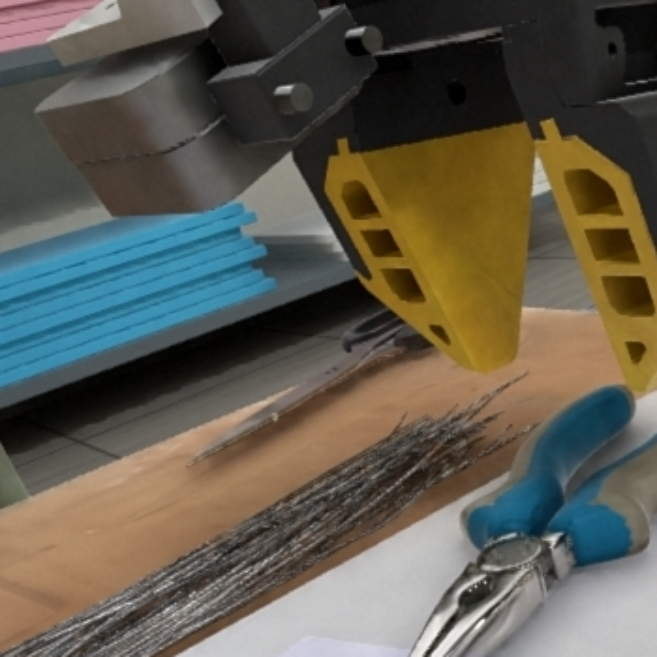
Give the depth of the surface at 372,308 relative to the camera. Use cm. It's about 209.5 centimetres away.
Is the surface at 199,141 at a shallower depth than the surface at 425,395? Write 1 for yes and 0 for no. 1
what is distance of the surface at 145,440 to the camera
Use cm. Approximately 165.3 centimetres.
